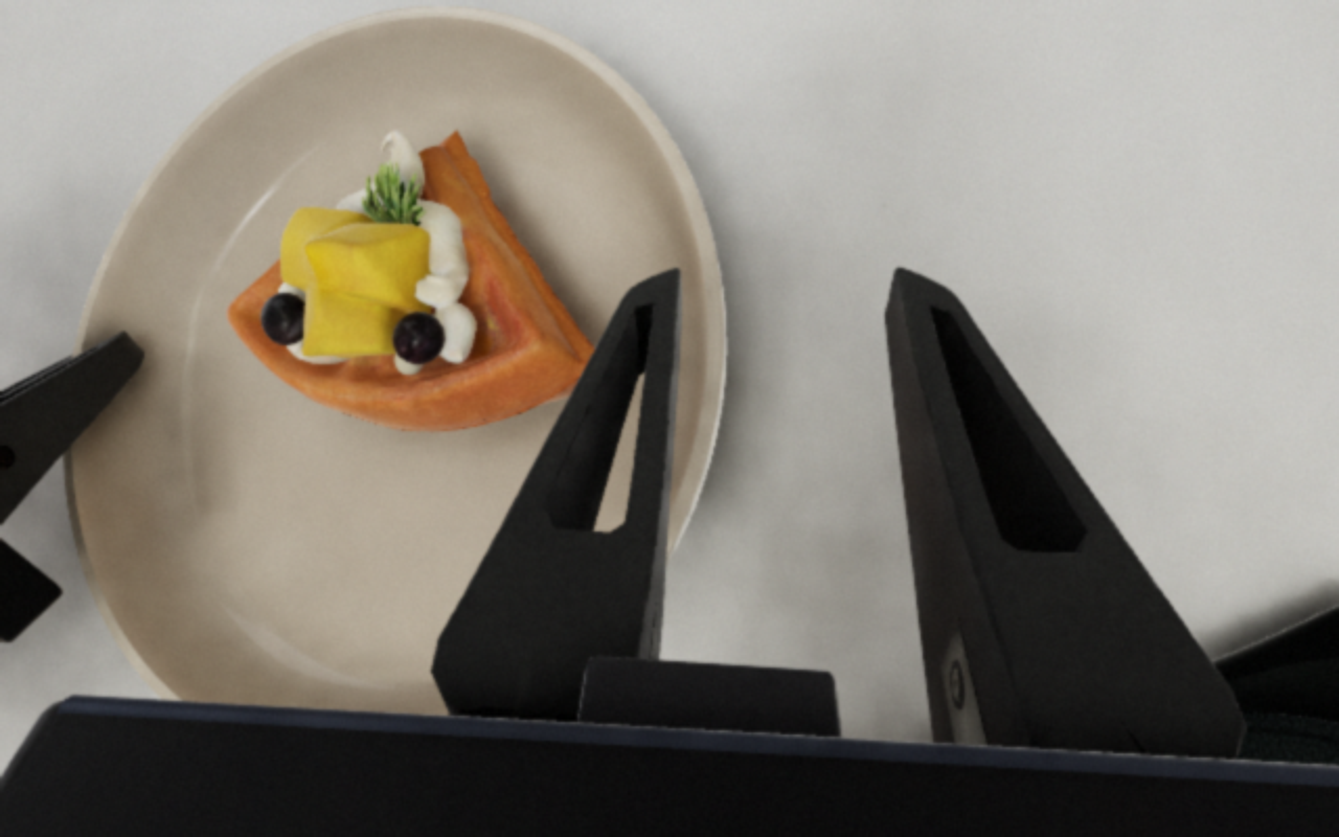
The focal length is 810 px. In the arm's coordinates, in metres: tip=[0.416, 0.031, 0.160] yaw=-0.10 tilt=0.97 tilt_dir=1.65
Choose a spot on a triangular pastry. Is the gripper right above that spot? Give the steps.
Triangular pastry: pixel (386, 283)
Going straight down, the gripper lands at: (849, 411)
Gap right in the picture ≈ -0.099 m
Gap up in the picture ≈ 0.020 m
Picture right, in the arm's axes = (cos(yaw), sin(yaw)) = (cos(-0.10), sin(-0.10)) = (0.995, -0.100)
Picture up, in the arm's axes = (-sin(yaw), cos(yaw)) = (0.100, 0.995)
Move = gap right × picture right + gap up × picture up = -0.099 × (0.995, -0.100) + 0.020 × (0.100, 0.995) = (-0.097, 0.030) m
New position = tip + move = (0.416, 0.031) + (-0.097, 0.030) = (0.319, 0.061) m
Length of the move = √((-0.097)² + 0.030²) = 0.102 m
Lined up (within 0.02 m)? 0.102 ≥ 0.02, so no
